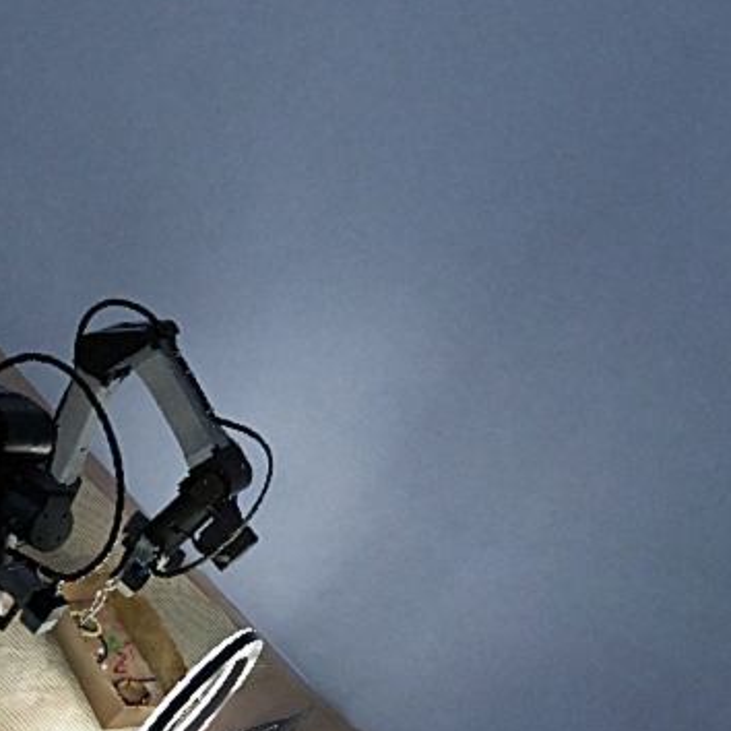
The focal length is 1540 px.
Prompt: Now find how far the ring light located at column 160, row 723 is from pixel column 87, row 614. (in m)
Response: 0.68m.

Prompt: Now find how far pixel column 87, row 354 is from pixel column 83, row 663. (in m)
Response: 0.45m.

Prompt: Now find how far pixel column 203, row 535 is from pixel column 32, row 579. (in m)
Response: 0.54m.

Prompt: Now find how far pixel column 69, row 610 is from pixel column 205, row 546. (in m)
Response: 0.23m.

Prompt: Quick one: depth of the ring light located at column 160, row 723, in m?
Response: 1.69m.

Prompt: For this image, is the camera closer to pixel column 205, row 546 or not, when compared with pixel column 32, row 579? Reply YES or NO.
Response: NO.

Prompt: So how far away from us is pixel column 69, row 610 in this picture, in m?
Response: 2.24m.

